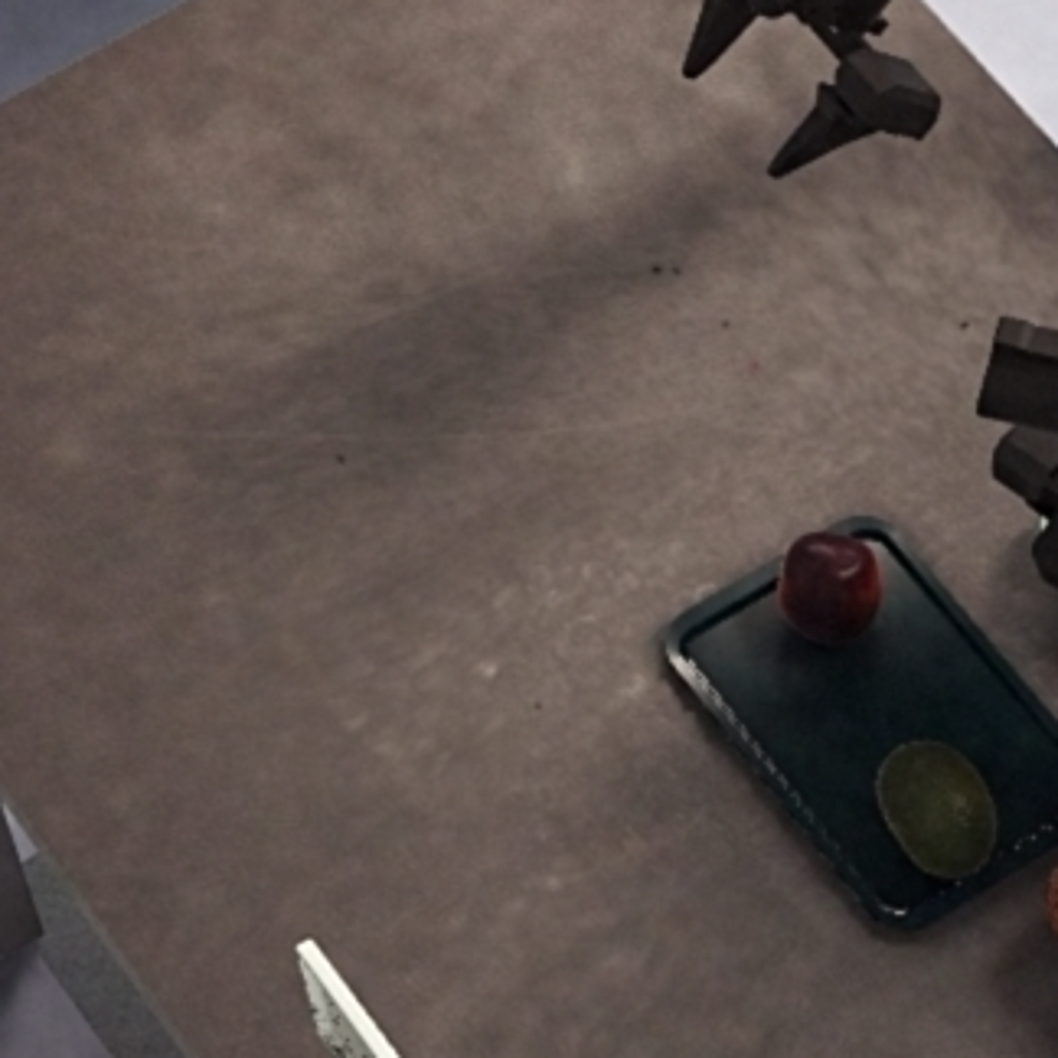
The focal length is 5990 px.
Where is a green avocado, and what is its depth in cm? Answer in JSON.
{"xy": [935, 811], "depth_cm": 347.5}
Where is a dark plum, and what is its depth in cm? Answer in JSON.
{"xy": [834, 566], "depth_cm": 357.0}
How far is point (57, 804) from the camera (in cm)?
360.4
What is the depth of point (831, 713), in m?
3.586
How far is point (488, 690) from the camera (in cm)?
362.4
